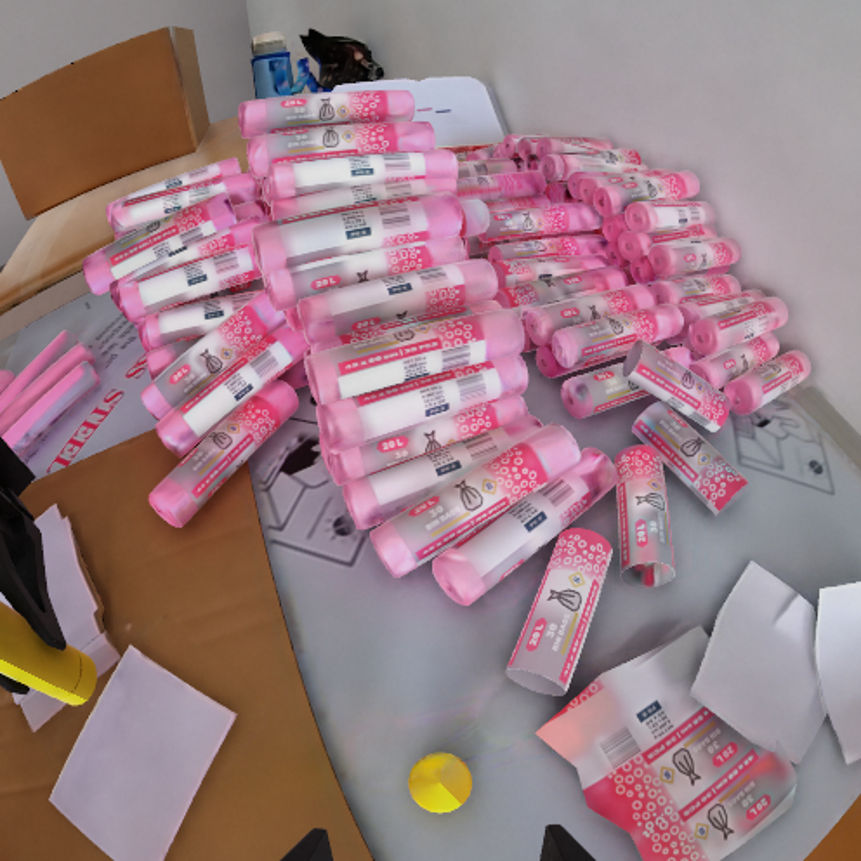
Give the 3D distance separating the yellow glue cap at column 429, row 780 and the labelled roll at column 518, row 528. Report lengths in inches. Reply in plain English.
Close to 5.1 inches.
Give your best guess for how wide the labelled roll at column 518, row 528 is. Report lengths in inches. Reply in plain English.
About 1.1 inches.
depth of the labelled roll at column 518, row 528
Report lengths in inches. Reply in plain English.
Roughly 9.7 inches.
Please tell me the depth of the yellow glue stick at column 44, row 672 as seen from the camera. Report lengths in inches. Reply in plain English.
5.4 inches or so.
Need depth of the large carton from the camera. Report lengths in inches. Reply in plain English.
I'd say 22.2 inches.
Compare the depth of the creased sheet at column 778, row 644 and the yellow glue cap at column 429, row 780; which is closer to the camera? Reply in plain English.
Going with the yellow glue cap.
